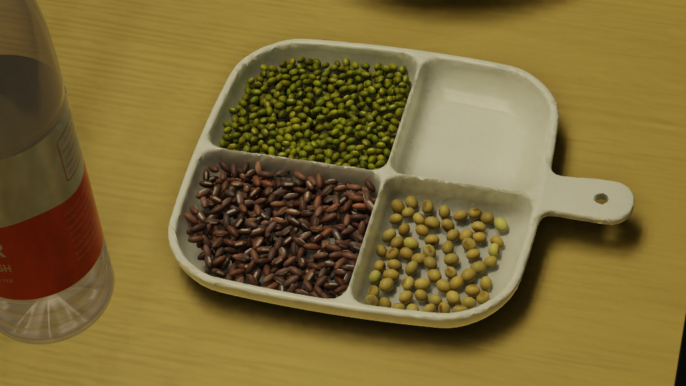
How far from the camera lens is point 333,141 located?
82.9 centimetres

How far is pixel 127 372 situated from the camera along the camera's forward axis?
0.766 m

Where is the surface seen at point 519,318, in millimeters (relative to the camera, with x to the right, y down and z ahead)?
(79, 56, 772)

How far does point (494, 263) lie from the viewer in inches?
30.80

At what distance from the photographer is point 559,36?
2.915ft

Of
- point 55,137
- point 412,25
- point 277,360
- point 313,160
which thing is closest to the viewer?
point 55,137

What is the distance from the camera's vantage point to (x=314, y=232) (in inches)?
31.40

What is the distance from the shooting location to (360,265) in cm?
77.5

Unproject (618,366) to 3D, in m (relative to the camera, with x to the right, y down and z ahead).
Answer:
(0.119, 0.075, 0.751)

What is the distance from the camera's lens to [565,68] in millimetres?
873

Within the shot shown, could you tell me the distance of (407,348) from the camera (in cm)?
76.5

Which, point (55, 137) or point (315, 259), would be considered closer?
point (55, 137)

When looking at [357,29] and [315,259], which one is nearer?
[315,259]

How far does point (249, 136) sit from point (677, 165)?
0.674 feet

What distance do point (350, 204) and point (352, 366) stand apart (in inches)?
3.23

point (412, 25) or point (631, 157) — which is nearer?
point (631, 157)

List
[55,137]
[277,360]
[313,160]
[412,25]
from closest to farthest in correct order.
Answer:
[55,137], [277,360], [313,160], [412,25]

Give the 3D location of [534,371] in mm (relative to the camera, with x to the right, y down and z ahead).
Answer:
(83, 78, 752)

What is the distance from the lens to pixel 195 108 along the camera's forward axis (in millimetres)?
872

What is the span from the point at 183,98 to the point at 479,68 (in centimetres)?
15.0

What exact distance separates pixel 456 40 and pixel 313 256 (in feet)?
0.543

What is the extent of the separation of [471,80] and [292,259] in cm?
14.2

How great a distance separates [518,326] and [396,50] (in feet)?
0.549
